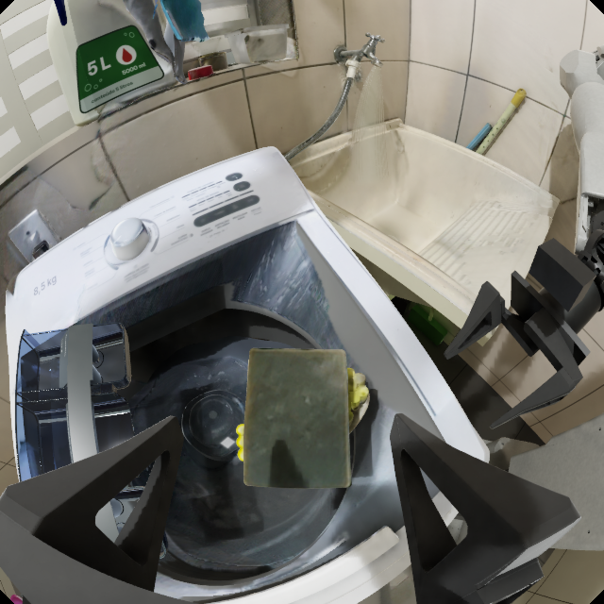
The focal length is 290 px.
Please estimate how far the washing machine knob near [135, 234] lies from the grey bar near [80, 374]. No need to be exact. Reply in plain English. Estimated: 20 cm.
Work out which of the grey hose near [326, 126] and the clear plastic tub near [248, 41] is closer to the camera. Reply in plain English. I'd say the clear plastic tub.
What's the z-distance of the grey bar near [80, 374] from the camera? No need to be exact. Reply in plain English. That's 22 cm.
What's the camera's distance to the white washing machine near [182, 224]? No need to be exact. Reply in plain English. That's 37 cm.
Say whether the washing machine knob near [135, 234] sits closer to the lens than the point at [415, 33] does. Yes
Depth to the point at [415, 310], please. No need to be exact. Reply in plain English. Roughly 135 cm from the viewpoint.
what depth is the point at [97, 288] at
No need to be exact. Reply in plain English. It's about 33 cm away.
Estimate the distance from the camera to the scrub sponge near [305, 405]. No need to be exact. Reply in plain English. Looks like 21 cm.
